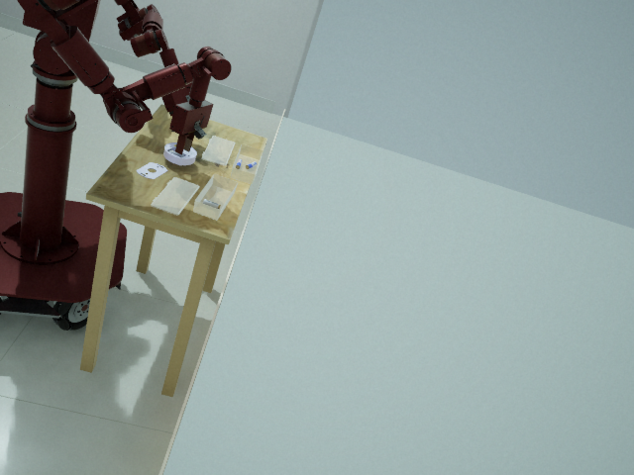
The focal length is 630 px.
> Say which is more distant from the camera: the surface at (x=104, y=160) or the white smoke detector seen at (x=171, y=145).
The surface at (x=104, y=160).
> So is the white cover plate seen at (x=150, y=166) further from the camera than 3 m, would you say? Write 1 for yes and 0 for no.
0
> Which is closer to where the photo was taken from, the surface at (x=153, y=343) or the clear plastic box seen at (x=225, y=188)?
The clear plastic box seen at (x=225, y=188).
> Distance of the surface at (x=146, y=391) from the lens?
About 2.1 m.
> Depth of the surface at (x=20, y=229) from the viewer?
About 2.1 m.
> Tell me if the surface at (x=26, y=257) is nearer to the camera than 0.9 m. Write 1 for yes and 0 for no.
0
